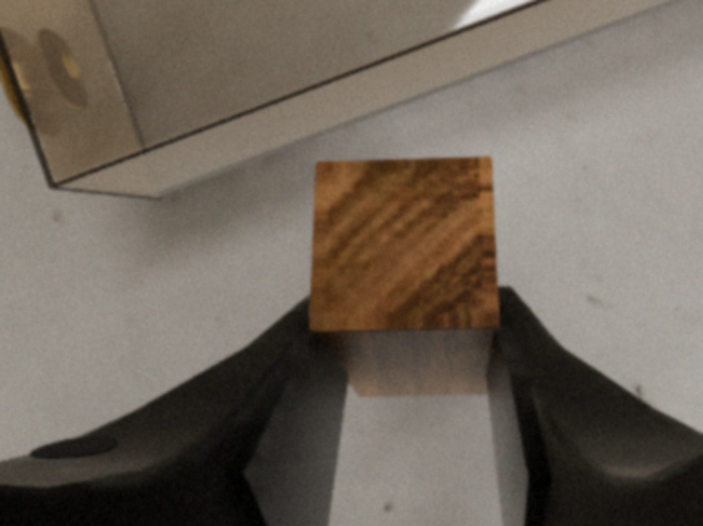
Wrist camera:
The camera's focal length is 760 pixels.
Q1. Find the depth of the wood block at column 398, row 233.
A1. The distance from the camera to the wood block at column 398, row 233 comes out to 121 millimetres.

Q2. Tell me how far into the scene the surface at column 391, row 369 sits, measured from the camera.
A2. The surface at column 391, row 369 appears at a camera distance of 142 millimetres.

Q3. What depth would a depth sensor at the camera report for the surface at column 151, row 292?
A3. Along the camera's viewing axis, the surface at column 151, row 292 is 259 millimetres out.

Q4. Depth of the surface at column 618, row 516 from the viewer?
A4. Measured from the camera, the surface at column 618, row 516 is 51 millimetres away.

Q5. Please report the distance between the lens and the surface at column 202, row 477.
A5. From the viewpoint of this photo, the surface at column 202, row 477 is 78 millimetres away.

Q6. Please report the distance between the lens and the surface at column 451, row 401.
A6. The surface at column 451, row 401 appears at a camera distance of 242 millimetres.

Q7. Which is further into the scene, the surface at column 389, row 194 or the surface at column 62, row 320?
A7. Of the surface at column 389, row 194 and the surface at column 62, row 320, the one with the larger depth is the surface at column 62, row 320.

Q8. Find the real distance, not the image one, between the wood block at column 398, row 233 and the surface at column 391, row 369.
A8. The wood block at column 398, row 233 and the surface at column 391, row 369 are 33 millimetres apart.

